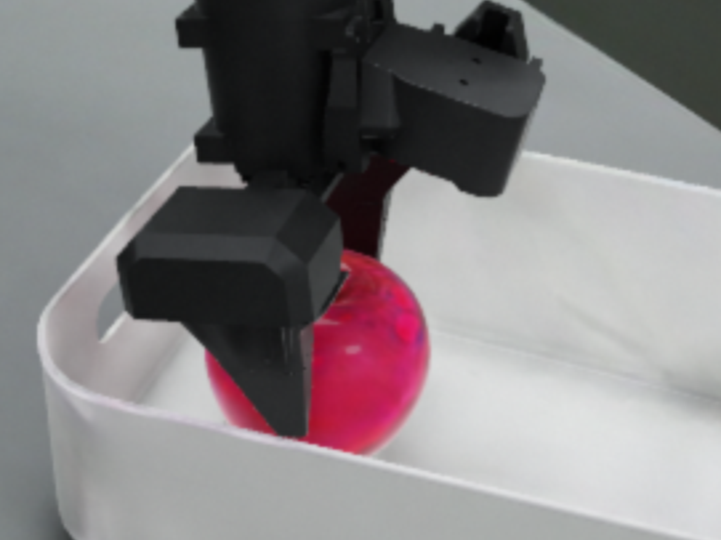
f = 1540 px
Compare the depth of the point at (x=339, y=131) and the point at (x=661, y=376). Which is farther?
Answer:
point at (x=661, y=376)
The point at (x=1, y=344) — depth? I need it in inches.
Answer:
25.5
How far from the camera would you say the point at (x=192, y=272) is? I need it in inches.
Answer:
18.2
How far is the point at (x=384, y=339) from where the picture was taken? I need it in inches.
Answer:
21.3
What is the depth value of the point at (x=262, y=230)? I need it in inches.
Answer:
18.1
